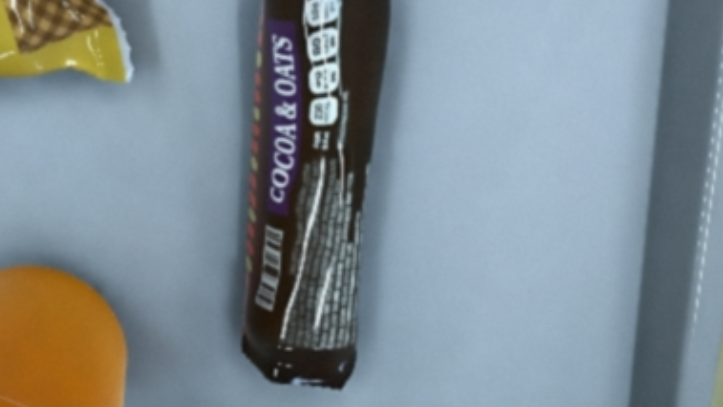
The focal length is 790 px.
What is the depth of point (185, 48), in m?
0.222
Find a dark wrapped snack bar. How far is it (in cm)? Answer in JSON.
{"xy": [342, 52], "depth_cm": 19.5}
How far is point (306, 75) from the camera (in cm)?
19.6
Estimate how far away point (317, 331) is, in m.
0.230
